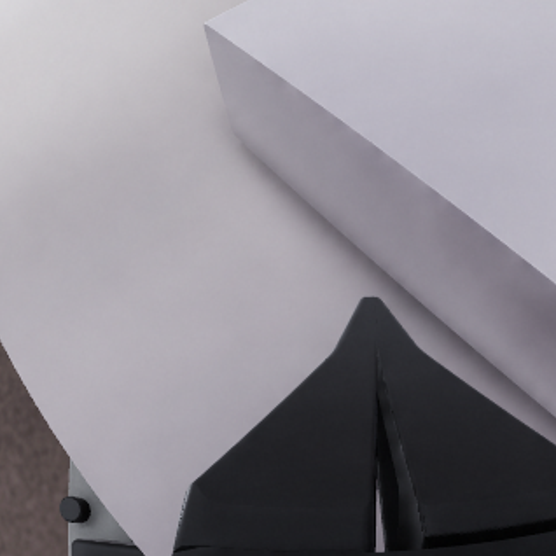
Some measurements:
How far are the white box at (551, 105) and the spot at pixel (291, 107) from each other? In cm, please. Round it. Answer in JSON. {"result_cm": 8}
How far are the spot at pixel (139, 277) and the spot at pixel (537, 118) from each other? In cm, please. Round it. Answer in JSON. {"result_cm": 15}
How far are the spot at pixel (145, 312) and the spot at pixel (499, 371) from each other? In cm, please. Round it. Answer in JSON. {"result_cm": 13}
How far are the spot at pixel (341, 292) and the spot at pixel (493, 418) from each other? In cm, please. Round it. Answer in JSON. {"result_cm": 12}
Tell me the distance from the camera to the white box at (551, 105). In cm, please. Round it. Answer in JSON. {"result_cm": 12}
Check: the spot at pixel (341, 292) nearer than 30 cm to camera? Answer in JSON. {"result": true}
What's the depth to the spot at pixel (291, 107)? In cm, please. Round it. Answer in JSON. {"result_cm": 15}
Is the camera closer to the spot at pixel (493, 418) than to the spot at pixel (499, 371)? Answer in JSON. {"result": true}
